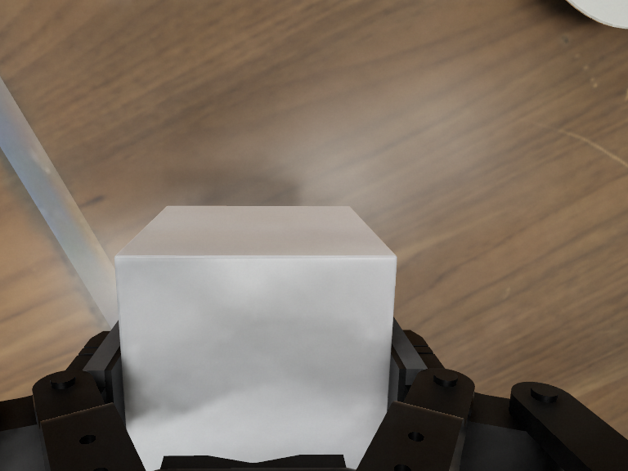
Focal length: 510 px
The actual distance between the spot at pixel (308, 37) and the spot at pixel (150, 286) is close to 138 mm.
The spot at pixel (585, 140) appears at a camera distance of 233 mm.
Relative to the spot at pixel (156, 307), the spot at pixel (276, 201) is further back by 109 mm.
In the comparison between the spot at pixel (308, 37) and the spot at pixel (150, 286), the closer to the camera is the spot at pixel (150, 286).
The spot at pixel (162, 217) has a depth from the camera of 155 mm.
